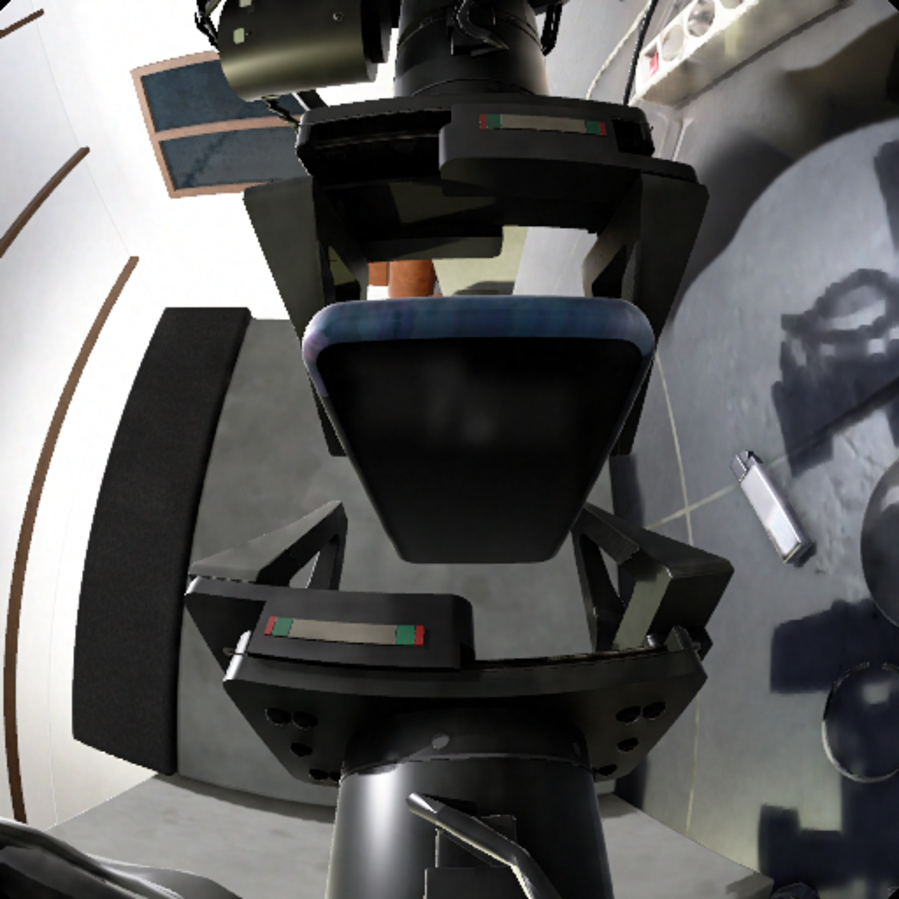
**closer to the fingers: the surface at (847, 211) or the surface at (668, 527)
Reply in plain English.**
Looks like the surface at (668, 527).

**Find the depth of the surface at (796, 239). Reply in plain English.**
About 17.5 centimeters.

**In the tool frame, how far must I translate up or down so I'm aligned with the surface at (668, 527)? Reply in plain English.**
In the gripper's frame, the vertical correction needed to align with the surface at (668, 527) is 9.6 centimeters down.

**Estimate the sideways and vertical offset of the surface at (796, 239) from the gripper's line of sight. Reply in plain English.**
19.9 centimeters right and 13.1 centimeters up to line up with the surface at (796, 239).

